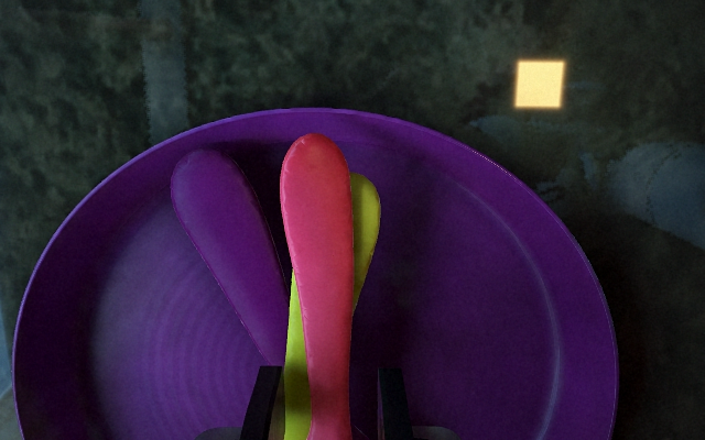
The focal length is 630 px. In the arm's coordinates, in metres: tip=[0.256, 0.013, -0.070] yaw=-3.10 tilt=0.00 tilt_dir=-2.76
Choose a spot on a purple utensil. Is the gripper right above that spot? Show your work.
Purple utensil: at (227, 238)
Going straight down, the gripper lands at: (332, 388)
Gap right in the picture: about -0.031 m
Gap up in the picture: about 0.046 m
Picture right, in the arm's axes = (cos(yaw), sin(yaw)) = (cos(-3.10), sin(-3.10)) = (-0.999, -0.042)
Picture up, in the arm's axes = (-sin(yaw), cos(yaw)) = (0.042, -0.999)
Move = gap right * picture right + gap up * picture up = -0.031 * (-0.999, -0.042) + 0.046 * (0.042, -0.999) = (0.033, -0.045) m
Goal = tip + move = (0.256, 0.013) + (0.033, -0.045) = (0.289, -0.032) m
Length of the move = sqrt(0.033^2 + (-0.045)^2) = 0.056 m
Lined up (within 0.02 m)? 0.056 >= 0.02, so no
